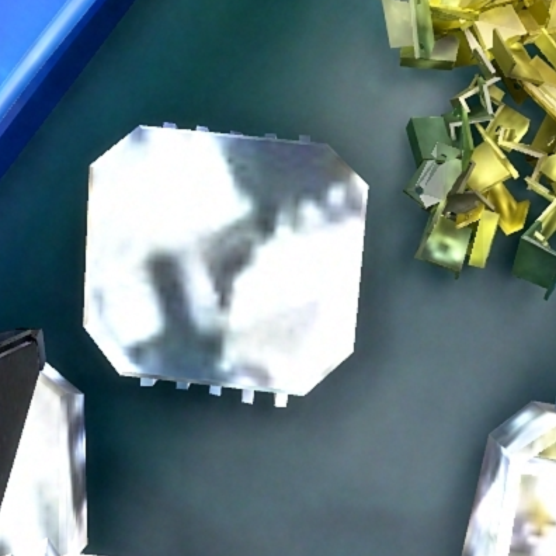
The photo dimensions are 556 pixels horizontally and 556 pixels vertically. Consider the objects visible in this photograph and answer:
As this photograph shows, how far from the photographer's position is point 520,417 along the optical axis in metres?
0.142

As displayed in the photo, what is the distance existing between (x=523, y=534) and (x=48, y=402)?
0.272 feet

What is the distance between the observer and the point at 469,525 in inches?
5.63

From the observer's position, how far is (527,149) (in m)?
0.136

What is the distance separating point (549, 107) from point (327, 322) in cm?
5.5

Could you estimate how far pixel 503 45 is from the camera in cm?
13.7

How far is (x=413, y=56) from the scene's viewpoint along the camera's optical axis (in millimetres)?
143

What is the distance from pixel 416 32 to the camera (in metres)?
0.134

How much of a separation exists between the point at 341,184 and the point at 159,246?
0.032 metres

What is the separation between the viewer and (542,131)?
143mm

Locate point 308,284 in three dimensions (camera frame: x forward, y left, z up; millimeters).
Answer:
(131, -5, -1)

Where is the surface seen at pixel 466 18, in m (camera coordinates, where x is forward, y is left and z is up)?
(0.139, -0.034, 0.046)

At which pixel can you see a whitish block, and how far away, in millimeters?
(169, 219), 131 millimeters

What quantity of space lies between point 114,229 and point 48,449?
0.037 meters

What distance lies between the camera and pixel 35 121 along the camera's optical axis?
0.145 metres
